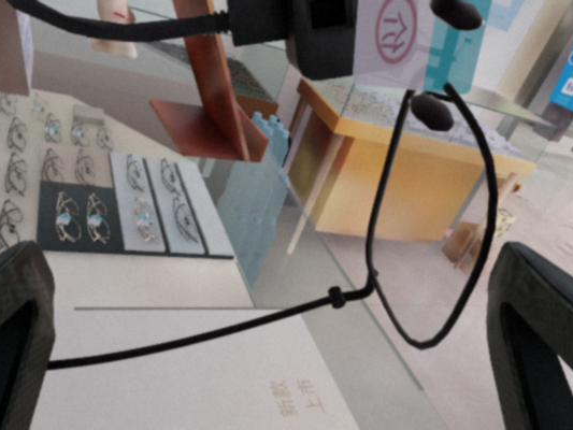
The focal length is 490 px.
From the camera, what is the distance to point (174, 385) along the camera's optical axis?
35.4 cm

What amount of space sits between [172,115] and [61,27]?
0.657m

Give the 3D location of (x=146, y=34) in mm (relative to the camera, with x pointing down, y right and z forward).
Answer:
(-60, -46, 161)

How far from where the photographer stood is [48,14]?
163mm

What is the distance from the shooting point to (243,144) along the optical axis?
732mm

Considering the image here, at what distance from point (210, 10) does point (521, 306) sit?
0.586 metres

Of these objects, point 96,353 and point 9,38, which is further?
point 9,38

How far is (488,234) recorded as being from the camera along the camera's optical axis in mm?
70

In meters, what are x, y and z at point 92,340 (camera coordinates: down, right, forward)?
(0.093, -0.145, 0.363)

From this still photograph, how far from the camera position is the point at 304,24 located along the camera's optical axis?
155 mm

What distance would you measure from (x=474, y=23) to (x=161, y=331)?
0.376m

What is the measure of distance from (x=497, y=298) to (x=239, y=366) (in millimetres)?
319

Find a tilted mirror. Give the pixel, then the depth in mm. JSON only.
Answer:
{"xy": [224, 131], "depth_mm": 807}

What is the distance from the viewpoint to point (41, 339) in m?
0.099

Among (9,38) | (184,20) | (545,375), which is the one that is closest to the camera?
(545,375)

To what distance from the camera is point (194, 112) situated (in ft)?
2.782

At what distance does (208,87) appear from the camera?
0.780 meters
